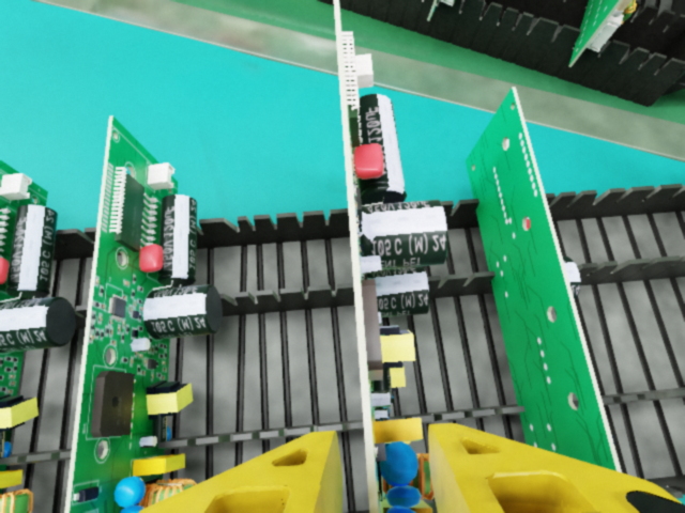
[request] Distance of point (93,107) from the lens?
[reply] Approximately 28.4 cm.
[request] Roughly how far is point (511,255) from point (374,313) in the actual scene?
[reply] roughly 11.7 cm
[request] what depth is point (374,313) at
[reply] Approximately 10.3 cm.
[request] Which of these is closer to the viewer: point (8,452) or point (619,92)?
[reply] Closer: point (8,452)
